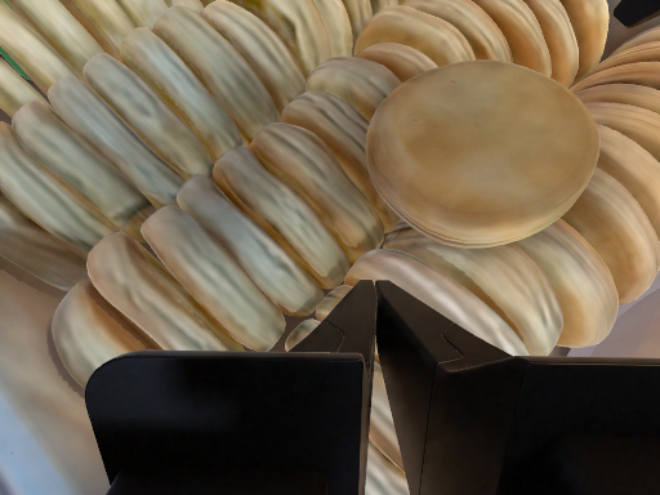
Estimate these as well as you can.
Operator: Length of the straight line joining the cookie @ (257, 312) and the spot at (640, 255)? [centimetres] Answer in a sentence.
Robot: My estimate is 17.4 cm.
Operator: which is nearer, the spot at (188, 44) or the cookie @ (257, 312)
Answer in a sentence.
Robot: The cookie @ (257, 312) is closest.
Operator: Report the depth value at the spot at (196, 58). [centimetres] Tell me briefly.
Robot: Depth: 21.2 cm.
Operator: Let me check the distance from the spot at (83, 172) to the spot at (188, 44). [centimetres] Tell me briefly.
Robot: Close to 9.3 cm.
